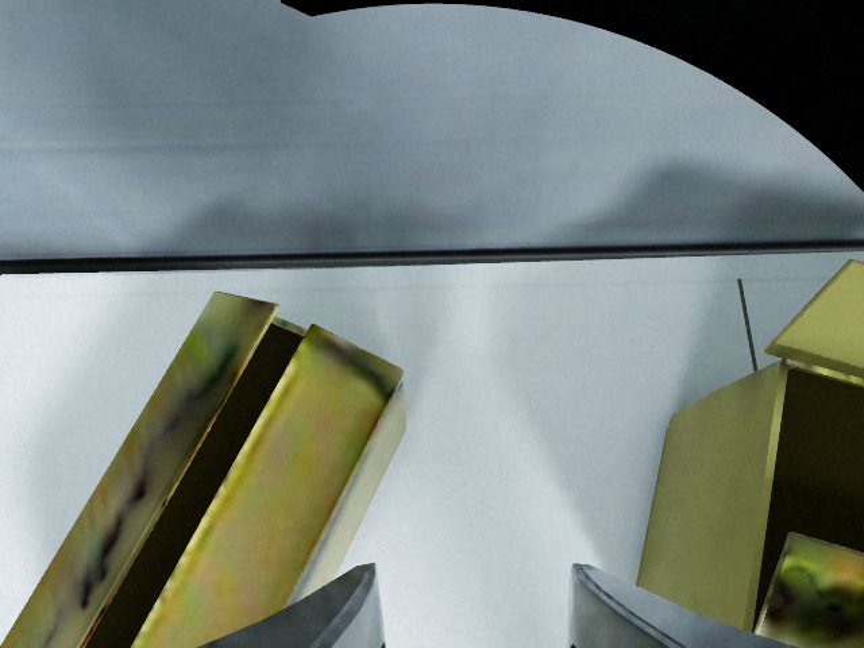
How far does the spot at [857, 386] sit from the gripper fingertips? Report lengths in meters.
0.188 m
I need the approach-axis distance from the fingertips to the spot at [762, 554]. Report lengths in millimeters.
100 mm
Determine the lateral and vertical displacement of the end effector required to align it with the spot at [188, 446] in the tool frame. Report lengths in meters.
left: 0.082 m, down: 0.014 m
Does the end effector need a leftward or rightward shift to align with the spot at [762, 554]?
right
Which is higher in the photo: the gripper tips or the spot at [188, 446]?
the spot at [188, 446]
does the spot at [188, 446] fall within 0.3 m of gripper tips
yes
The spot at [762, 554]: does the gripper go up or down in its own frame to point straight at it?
down
